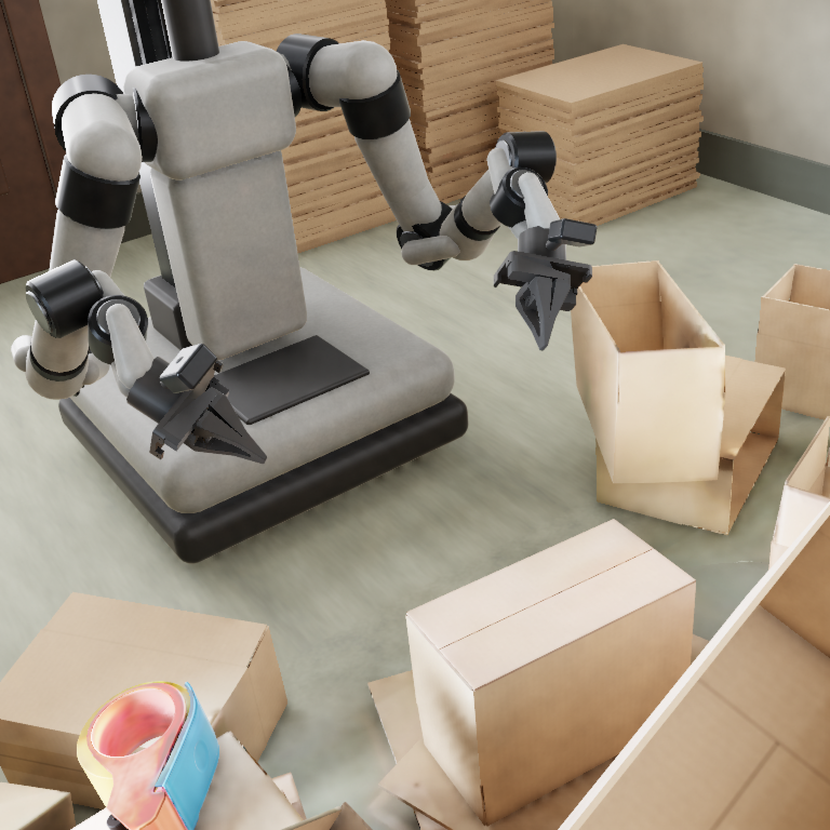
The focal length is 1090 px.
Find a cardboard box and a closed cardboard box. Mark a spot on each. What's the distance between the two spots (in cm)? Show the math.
Cardboard box: pixel (655, 397), depth ≈ 131.3 cm
Closed cardboard box: pixel (556, 699), depth ≈ 104.2 cm
Gap in the image plane ≈ 33.4 cm
Depth gap = 131.3 - 104.2 = 27.1 cm
Total distance = √(gap in the image plane² + depth gap²) = √(33.4² + 27.1²) = 43.0 cm
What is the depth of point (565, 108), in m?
2.231
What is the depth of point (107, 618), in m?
1.249
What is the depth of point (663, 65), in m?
2.372
